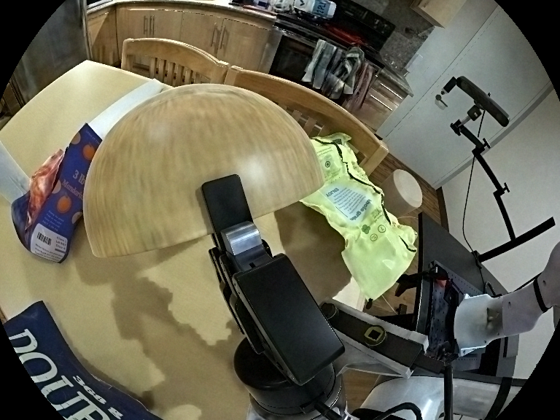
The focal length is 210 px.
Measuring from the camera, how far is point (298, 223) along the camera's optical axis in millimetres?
405

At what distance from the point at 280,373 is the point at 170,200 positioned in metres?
0.123

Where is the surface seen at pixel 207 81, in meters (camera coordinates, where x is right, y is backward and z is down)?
(-0.654, -1.538, -1.161)

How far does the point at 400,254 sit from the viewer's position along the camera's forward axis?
0.980 ft

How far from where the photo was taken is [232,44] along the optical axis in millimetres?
1195

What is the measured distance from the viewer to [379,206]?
1.110 feet

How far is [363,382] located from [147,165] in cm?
155.5

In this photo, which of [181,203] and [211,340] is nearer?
[181,203]

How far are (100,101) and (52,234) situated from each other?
42.2cm

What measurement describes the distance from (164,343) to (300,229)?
0.317 m

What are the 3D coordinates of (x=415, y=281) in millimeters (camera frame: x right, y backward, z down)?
(368, -457, 193)

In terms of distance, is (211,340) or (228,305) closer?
(228,305)

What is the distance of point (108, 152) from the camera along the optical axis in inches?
3.97

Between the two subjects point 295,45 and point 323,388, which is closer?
point 323,388

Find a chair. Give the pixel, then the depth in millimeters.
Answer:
[195, 61], 445 millimeters

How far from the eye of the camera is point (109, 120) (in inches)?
13.34

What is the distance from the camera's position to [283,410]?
0.102 meters

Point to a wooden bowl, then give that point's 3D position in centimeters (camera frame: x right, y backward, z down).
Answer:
(157, 159), at (-6.7, -9.7, -2.8)

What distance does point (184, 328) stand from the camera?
256 mm
